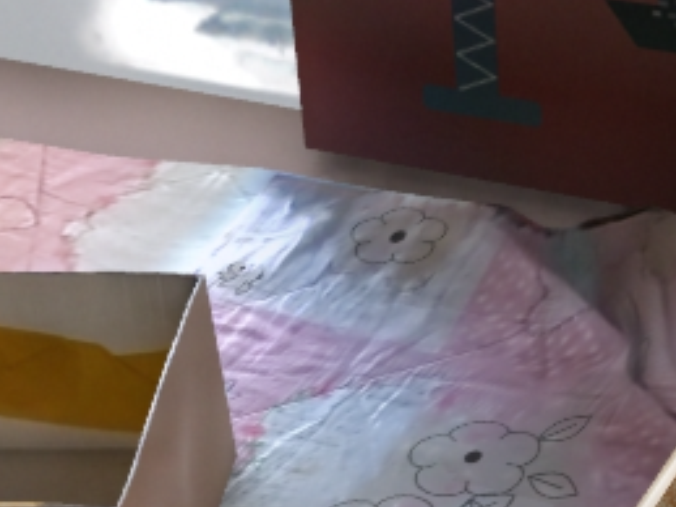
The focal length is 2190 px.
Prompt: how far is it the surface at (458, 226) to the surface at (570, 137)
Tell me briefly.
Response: About 11 cm.

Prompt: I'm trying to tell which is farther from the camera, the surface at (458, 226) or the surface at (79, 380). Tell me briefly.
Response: The surface at (458, 226) is deeper.

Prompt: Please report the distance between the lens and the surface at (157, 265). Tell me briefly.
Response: That's 152 cm.

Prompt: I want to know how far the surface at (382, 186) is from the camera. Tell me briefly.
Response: That's 163 cm.

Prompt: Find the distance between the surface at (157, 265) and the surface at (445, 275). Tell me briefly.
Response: 20 cm

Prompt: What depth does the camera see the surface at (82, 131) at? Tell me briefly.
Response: About 176 cm from the camera.

